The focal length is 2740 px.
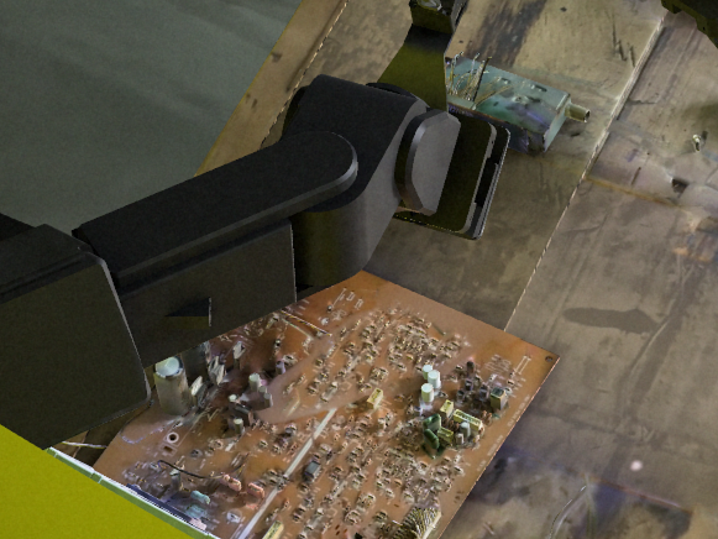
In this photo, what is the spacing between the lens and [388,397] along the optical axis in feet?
5.210

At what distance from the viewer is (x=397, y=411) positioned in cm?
158.2

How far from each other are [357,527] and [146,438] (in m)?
0.139

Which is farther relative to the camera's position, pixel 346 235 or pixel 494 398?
pixel 494 398

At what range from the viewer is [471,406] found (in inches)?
62.21

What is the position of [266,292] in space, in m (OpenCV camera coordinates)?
(-0.048, 0.012, 1.429)

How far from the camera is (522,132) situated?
5.524 feet

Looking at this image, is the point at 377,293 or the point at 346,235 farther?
the point at 377,293

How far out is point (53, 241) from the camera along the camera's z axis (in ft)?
4.539

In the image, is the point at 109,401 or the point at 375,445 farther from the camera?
the point at 375,445

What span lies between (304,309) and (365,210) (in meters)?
0.207

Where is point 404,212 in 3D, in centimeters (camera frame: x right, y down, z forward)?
(2.6, -3.3, 156.1)

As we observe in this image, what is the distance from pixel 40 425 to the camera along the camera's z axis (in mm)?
1344

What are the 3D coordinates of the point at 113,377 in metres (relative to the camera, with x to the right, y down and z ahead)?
(-0.121, 0.053, 1.355)

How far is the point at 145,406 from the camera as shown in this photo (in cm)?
159.7

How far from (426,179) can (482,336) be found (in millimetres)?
146

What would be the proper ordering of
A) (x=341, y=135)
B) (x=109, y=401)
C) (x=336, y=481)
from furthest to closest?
(x=336, y=481), (x=341, y=135), (x=109, y=401)

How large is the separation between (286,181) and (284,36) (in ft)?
1.230

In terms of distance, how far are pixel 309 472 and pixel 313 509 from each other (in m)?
0.023

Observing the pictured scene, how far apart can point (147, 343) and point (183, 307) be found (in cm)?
2.7

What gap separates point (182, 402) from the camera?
1.582 meters

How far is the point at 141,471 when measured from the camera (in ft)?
5.150

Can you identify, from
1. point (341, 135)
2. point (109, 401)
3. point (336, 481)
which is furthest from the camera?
point (336, 481)
